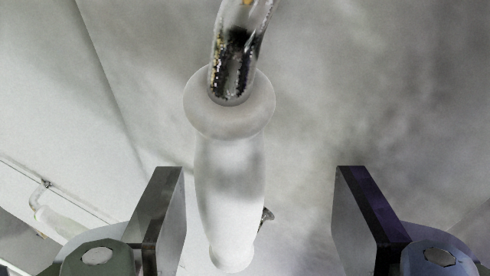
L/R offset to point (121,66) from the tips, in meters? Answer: left 0.046
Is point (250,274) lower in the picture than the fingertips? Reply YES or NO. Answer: YES
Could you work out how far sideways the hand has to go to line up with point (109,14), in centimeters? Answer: left 4.3
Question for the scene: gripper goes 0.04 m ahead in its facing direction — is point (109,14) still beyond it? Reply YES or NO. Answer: NO
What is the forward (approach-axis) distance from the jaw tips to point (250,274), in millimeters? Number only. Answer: 127
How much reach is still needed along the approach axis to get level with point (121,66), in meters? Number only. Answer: 0.038
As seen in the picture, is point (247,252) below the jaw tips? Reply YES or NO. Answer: YES
